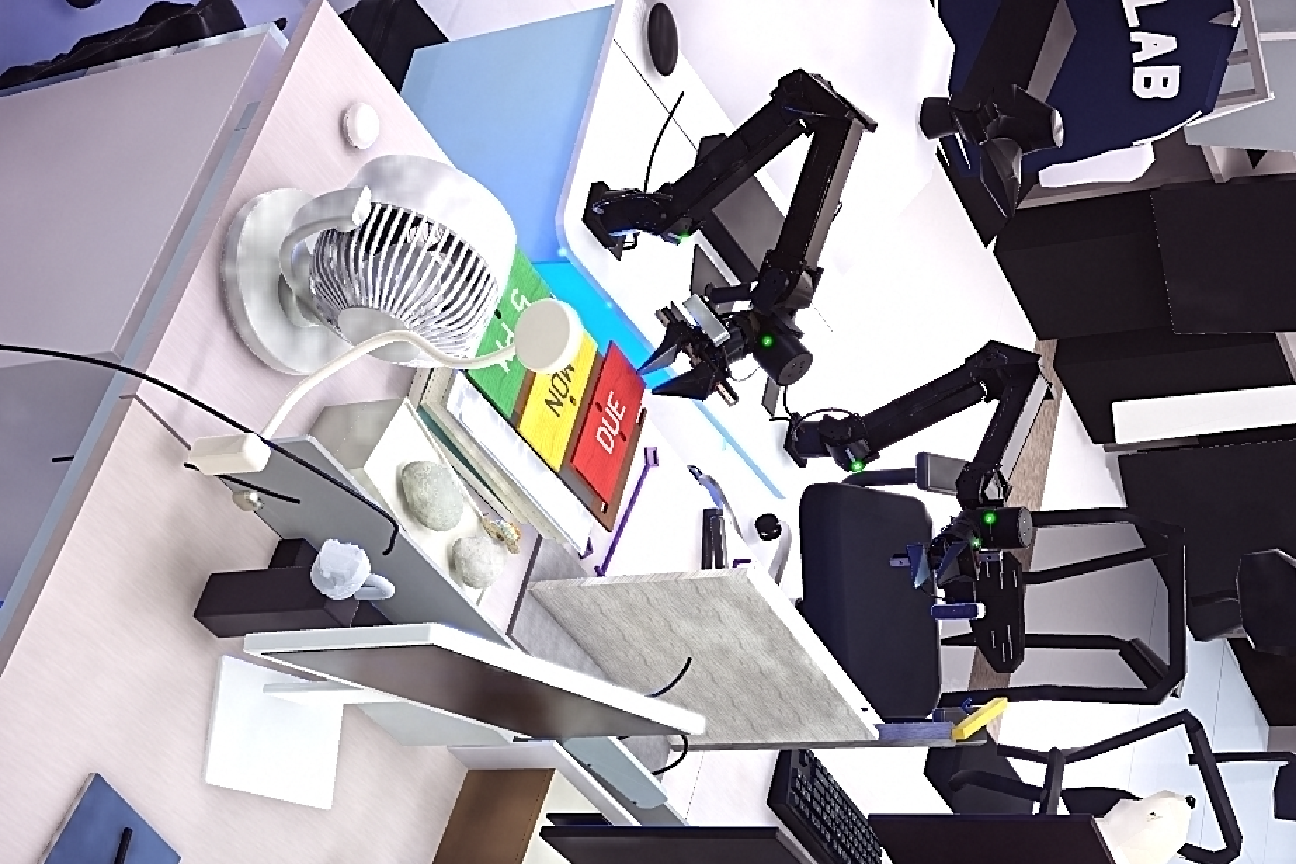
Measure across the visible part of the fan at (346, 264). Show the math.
Physical size: about 31.5 cm
Edge pixels: (221, 277), (515, 247)
Apparent size = sqrt((515 - 221)^2 + (277 - 247)^2) = 296 px
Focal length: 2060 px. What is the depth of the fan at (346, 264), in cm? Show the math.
Depth = focal length * physical size / apparent size = 2060 * 31.5 / 296 = 219.2 cm
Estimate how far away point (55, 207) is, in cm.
240.5
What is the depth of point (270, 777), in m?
2.217
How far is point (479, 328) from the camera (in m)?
2.179
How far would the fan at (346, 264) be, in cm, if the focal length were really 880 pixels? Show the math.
Depth = focal length * physical size / apparent size = 880 * 31.5 / 296 = 93.6 cm
